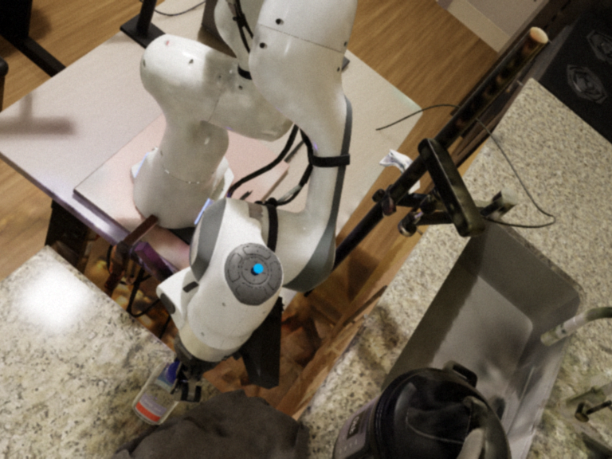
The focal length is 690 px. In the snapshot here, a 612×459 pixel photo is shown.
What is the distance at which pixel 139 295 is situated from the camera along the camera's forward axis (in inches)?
86.91

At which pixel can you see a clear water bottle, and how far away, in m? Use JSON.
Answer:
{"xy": [150, 409], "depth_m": 1.113}

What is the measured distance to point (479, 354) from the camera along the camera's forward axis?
1.804 m

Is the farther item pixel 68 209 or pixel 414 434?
pixel 68 209

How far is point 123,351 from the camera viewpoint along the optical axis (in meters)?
1.211

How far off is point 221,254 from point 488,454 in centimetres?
59.8

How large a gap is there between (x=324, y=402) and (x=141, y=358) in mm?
353

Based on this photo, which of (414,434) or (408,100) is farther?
(408,100)

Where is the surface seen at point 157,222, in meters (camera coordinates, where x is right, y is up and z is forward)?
(-0.283, 0.013, 1.326)

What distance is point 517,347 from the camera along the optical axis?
186.9 centimetres

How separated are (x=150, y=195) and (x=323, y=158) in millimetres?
549

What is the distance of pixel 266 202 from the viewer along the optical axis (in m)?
0.887

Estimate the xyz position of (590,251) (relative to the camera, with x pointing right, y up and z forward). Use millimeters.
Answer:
(777, -60, 1861)

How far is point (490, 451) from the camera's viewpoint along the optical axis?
1106mm

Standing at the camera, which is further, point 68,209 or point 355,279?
point 355,279

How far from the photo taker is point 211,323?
81.0 centimetres

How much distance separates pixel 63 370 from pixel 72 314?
4.03 inches

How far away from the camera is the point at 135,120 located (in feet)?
4.800
